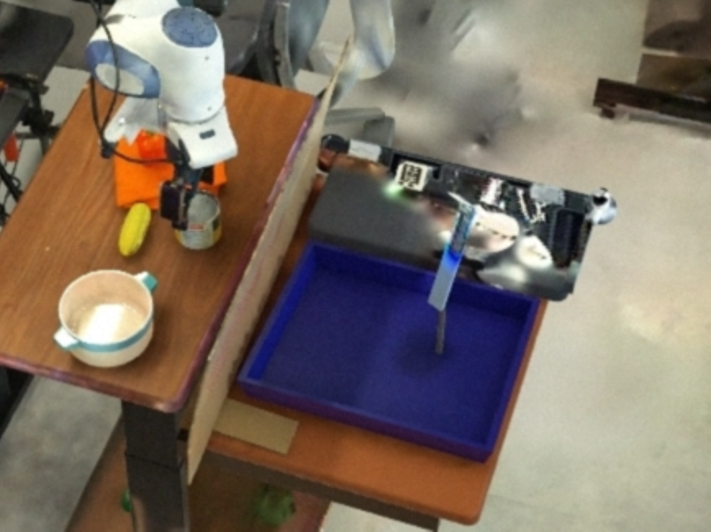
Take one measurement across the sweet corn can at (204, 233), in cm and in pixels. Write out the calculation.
Physical span ≈ 6.0 cm
Edge pixels: (180, 242), (221, 228)
Span in the image = √((221 − 180)² + (242 − 228)²) = 43 px
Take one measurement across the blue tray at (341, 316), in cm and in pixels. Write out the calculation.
Physical span ≈ 34.8 cm
Edge pixels: (271, 312), (514, 382)
Span in the image = √((514 − 271)² + (382 − 312)²) = 253 px
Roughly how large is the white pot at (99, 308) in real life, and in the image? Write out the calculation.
Physical span ≈ 13.5 cm
Edge pixels: (100, 366), (109, 270)
Span in the image = √((109 − 100)² + (366 − 270)²) = 96 px
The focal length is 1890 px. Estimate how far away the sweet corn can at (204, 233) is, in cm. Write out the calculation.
Distance = focal length × physical span / span in the image = 1890 × 6.0 / 43 = 263.7 cm
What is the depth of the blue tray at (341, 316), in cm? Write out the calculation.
Distance = focal length × physical span / span in the image = 1890 × 34.8 / 253 = 260.0 cm
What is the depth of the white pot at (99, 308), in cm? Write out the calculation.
Distance = focal length × physical span / span in the image = 1890 × 13.5 / 96 = 265.8 cm
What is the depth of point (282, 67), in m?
3.122
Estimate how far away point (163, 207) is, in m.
2.524
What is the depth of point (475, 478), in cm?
250.5
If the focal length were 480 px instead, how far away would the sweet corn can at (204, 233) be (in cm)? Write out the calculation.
Distance = focal length × physical span / span in the image = 480 × 6.0 / 43 = 67.0 cm
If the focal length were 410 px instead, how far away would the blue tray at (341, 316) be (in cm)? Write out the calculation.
Distance = focal length × physical span / span in the image = 410 × 34.8 / 253 = 56.4 cm
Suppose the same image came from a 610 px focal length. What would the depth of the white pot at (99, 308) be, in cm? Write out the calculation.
Distance = focal length × physical span / span in the image = 610 × 13.5 / 96 = 85.8 cm
